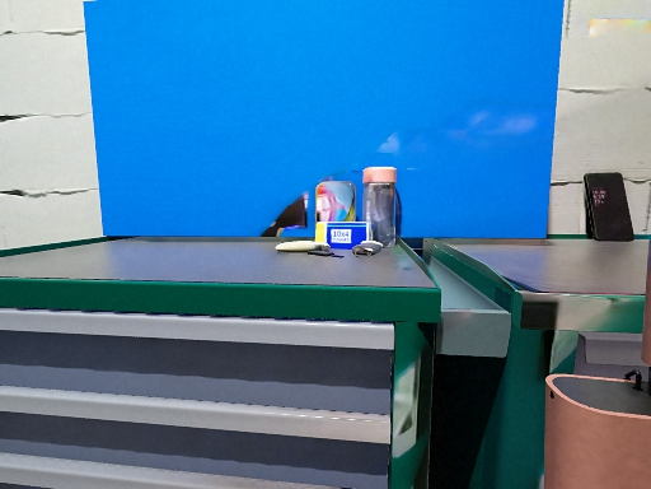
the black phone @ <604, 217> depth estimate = 0.662 m
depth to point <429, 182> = 0.621 m
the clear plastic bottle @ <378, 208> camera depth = 0.573 m
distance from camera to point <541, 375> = 0.296 m
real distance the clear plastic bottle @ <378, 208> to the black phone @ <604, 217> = 0.525 m
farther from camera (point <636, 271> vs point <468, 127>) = Point <468, 127>
